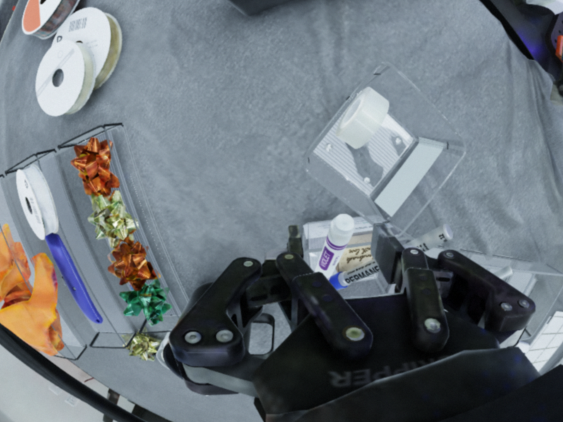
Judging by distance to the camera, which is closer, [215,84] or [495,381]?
[495,381]

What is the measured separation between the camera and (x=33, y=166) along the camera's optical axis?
0.20 metres

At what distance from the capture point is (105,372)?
1.348 feet

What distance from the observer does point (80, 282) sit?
0.26 meters

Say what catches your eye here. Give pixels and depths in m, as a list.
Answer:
- white tape roll (366, 116): 0.193 m
- white ribbon spool (80, 29): 0.190 m
- gold bow (120, 223): 0.249 m

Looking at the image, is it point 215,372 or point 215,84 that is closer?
point 215,372

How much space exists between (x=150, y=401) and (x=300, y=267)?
0.58 metres

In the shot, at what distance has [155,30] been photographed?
215 mm

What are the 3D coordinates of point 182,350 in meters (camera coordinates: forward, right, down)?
(0.070, -0.029, 0.042)

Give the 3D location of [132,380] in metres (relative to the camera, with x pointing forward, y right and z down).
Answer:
(0.408, -0.290, 0.337)

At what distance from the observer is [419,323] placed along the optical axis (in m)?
0.07

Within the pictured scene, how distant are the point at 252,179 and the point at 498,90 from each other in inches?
12.14

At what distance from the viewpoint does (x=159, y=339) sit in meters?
0.35

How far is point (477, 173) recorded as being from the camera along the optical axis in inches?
10.32

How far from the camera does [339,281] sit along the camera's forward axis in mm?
257

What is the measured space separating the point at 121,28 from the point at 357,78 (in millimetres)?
259

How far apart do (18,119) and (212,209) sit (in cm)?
32.9

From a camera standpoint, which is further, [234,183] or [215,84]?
[234,183]
